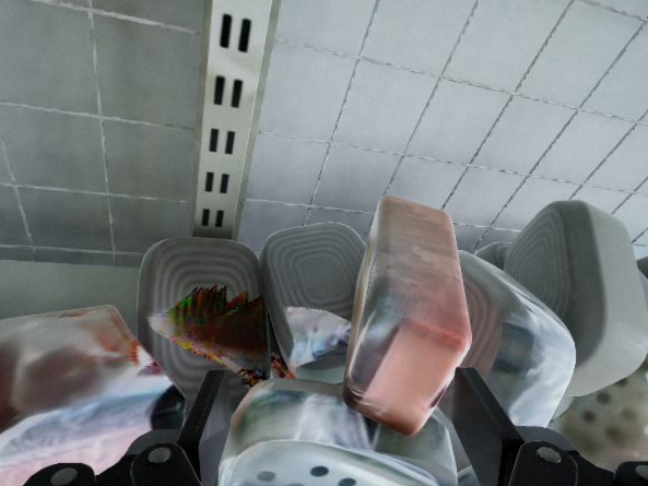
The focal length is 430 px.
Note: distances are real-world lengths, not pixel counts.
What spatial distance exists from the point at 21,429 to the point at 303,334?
0.15m

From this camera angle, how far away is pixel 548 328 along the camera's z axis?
0.734 feet

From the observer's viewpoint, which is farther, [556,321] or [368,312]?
[556,321]

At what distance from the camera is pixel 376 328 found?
18.8 cm

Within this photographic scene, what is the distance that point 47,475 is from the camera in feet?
0.29

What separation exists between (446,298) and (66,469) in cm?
15.0

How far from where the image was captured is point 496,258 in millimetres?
369

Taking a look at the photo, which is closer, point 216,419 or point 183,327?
point 216,419

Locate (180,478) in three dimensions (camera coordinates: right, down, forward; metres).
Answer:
(-0.030, 0.050, 0.090)

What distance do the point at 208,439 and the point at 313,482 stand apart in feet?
0.49

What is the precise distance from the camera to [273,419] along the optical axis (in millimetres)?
221

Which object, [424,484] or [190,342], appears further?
[190,342]

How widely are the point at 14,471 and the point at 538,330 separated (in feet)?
0.81

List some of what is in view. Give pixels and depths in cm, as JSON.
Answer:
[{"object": "salmon rectangular block", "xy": [409, 356], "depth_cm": 19.0}]

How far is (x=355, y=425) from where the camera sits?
229 mm

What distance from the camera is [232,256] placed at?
30.7 centimetres

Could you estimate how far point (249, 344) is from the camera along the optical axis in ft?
0.94

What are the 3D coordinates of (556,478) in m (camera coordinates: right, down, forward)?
(0.049, 0.050, 0.091)
